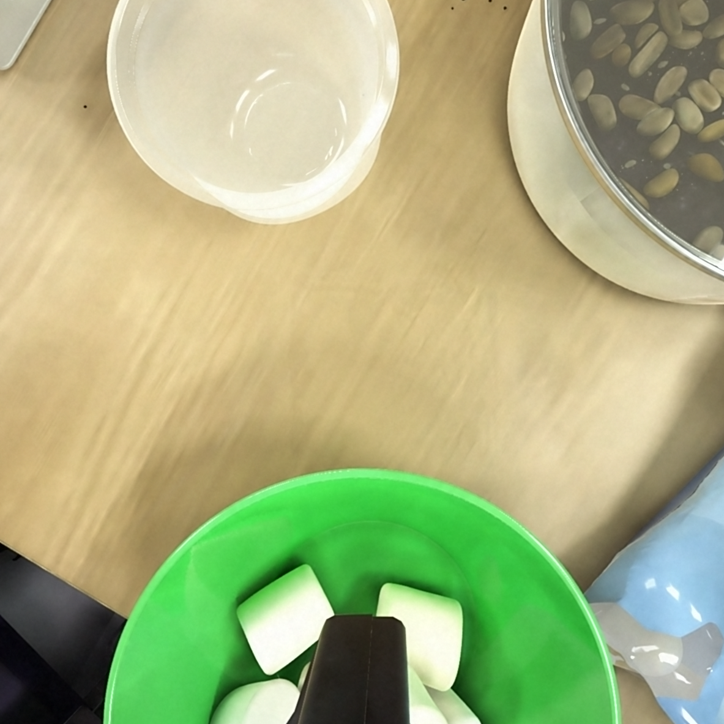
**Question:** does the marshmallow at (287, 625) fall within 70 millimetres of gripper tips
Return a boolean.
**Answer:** false

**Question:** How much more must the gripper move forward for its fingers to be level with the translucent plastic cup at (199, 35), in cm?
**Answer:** Approximately 13 centimetres.

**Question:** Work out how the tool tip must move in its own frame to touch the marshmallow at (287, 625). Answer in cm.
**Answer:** It's 3 centimetres to the left, 5 centimetres down and 13 centimetres forward.

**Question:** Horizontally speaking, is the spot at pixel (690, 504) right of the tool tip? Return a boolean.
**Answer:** true

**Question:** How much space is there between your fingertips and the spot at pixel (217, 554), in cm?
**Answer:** 14 centimetres, roughly.

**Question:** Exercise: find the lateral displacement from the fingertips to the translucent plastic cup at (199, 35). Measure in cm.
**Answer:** That's 7 centimetres to the left.

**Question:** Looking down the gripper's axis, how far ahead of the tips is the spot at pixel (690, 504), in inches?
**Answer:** It's 6 inches.

